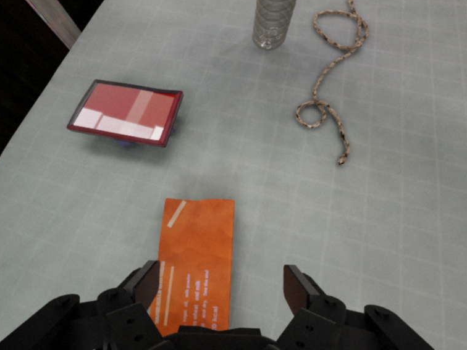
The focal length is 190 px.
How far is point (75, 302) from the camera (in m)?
0.085
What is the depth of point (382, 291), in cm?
23.8
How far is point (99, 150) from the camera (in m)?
0.308
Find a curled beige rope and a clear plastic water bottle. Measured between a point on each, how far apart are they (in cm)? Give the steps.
Curled beige rope: pixel (320, 107), depth ≈ 31.1 cm
Clear plastic water bottle: pixel (270, 26), depth ≈ 30.6 cm
Gap across the image ≈ 14.9 cm
Depth gap = 31.1 − 30.6 = 0.5 cm
Straight-line distance = √(gap across the image² + depth gap²) = √(14.9² + 0.5²) = 14.9 cm
